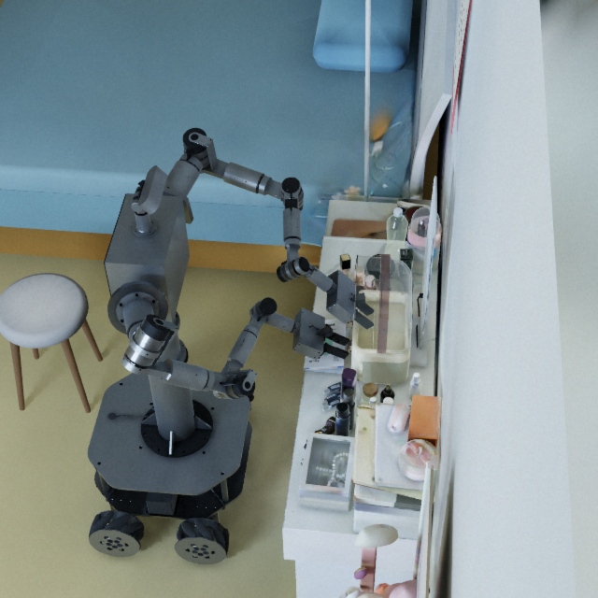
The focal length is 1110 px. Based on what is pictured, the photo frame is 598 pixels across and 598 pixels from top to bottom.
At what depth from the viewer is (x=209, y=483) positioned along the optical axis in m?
3.69

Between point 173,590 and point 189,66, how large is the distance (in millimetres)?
2305

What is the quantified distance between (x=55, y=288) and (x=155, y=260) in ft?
3.78

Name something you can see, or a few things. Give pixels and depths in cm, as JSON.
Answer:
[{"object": "cream cosmetic organizer", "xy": [390, 280], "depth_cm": 327.4}, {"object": "cream booklet", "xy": [361, 455], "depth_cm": 298.7}, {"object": "round pink container", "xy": [414, 451], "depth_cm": 291.8}, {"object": "gray jewelry box", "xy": [336, 473], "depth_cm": 308.3}, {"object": "table mirror", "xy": [416, 330], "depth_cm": 353.0}]

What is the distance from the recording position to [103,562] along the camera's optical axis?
384.7 centimetres

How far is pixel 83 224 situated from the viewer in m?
4.59

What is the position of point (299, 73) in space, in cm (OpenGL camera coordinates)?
(0.2, 98.5, -483.9)

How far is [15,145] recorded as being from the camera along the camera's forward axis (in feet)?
14.88

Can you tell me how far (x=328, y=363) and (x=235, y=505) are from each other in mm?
858

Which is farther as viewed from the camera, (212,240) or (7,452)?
(212,240)

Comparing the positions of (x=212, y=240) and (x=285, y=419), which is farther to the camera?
(x=212, y=240)

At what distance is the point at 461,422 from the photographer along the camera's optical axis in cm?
220.3

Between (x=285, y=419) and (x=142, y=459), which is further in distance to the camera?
(x=285, y=419)

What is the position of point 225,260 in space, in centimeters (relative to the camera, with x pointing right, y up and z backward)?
(-31.0, 16.4, -468.7)

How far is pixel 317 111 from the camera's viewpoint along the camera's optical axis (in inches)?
183.19

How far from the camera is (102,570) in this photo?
3.83 metres

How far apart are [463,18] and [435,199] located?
0.52 meters

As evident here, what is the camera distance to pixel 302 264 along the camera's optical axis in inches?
126.97
